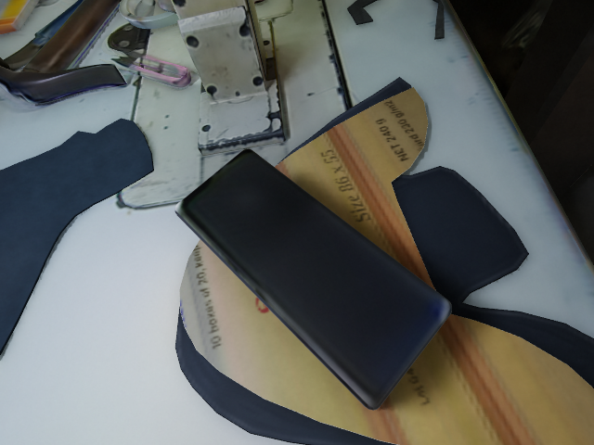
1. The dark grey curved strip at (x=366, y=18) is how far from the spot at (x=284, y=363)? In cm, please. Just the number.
29.8
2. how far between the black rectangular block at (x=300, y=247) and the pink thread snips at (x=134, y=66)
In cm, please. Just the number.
27.4
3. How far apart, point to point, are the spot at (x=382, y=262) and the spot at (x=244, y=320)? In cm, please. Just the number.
8.7
